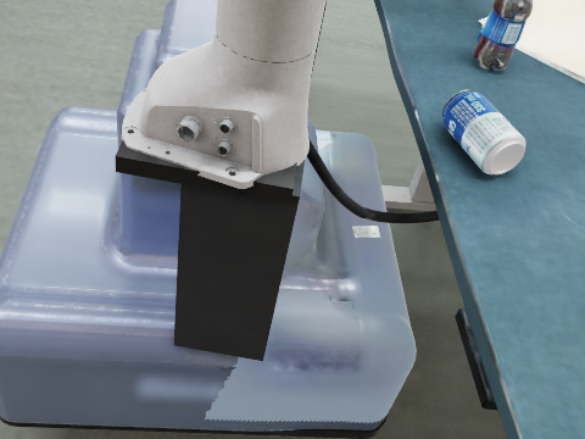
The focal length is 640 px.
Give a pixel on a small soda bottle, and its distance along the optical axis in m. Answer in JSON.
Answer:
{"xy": [502, 17], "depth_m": 0.965}

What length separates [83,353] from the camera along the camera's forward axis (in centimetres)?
98.4

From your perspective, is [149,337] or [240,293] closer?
[240,293]

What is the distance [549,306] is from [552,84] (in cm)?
48.0

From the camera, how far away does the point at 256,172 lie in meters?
0.726

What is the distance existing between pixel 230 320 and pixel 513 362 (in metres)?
0.430

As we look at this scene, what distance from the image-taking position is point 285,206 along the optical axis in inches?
30.09

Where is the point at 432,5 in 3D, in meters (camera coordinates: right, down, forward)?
(0.252, -0.387, 1.165)

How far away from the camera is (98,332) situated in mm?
979

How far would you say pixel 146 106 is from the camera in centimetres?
71.5

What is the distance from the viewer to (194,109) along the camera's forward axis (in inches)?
27.34

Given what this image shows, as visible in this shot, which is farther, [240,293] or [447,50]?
[447,50]

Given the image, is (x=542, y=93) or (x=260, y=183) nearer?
(x=260, y=183)

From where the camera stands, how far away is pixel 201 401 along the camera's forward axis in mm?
1091

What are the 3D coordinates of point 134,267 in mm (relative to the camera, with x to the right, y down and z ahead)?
(-266, 81, 1082)

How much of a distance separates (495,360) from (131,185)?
1.973 feet

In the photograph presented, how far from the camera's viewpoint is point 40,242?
1095 millimetres

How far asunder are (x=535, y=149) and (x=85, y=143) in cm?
85.4
